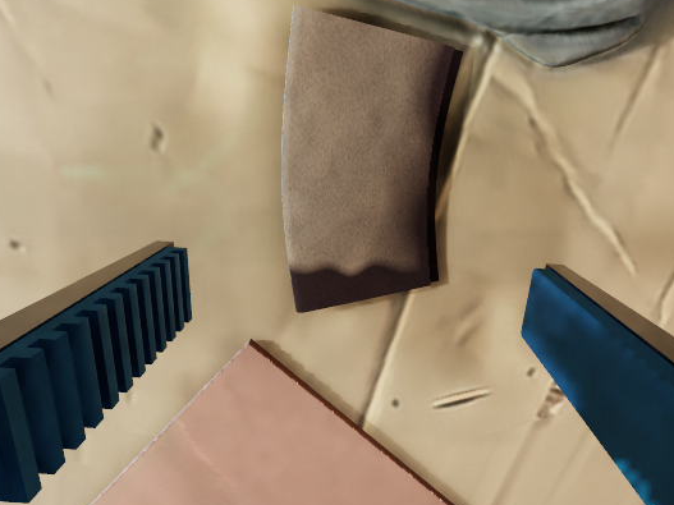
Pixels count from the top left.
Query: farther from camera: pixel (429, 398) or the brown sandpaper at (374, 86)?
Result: Pixel (429, 398)
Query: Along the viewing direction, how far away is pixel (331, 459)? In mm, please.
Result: 157 millimeters
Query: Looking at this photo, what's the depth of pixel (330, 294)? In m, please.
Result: 0.134 meters
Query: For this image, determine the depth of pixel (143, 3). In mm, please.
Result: 118 millimeters
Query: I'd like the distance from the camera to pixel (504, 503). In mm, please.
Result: 163 millimeters
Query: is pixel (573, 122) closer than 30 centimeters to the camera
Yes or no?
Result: Yes
